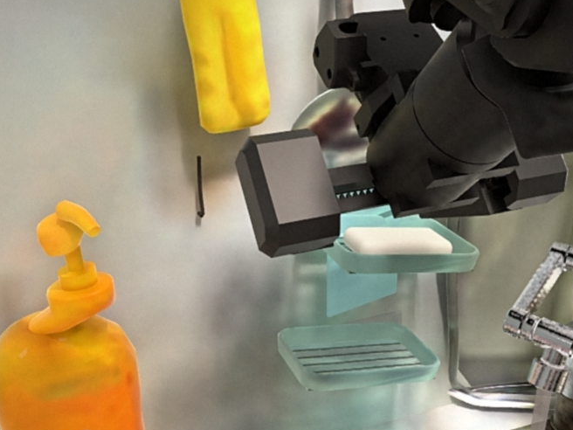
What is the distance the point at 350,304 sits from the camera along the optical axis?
0.673 meters

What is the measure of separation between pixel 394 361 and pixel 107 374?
0.252 metres

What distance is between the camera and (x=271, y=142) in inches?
15.22

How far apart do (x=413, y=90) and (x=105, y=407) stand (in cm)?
33.5

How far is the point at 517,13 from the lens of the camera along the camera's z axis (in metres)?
0.250

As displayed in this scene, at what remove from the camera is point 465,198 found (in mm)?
397

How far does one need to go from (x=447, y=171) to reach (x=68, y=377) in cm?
31.9

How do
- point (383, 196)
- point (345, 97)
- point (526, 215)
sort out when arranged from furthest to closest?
point (526, 215)
point (345, 97)
point (383, 196)

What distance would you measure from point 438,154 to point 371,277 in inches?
13.02

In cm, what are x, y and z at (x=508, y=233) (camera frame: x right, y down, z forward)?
(19.8, 1.7, 66.5)

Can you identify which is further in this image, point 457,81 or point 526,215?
point 526,215

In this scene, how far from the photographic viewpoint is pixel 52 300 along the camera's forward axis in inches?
20.26

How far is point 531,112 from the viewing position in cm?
28.7

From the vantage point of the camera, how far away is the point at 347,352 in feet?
2.172

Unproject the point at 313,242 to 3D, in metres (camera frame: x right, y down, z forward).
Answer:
(0.014, 0.014, 0.386)

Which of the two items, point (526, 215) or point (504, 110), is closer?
point (504, 110)

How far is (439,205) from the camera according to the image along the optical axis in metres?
0.394
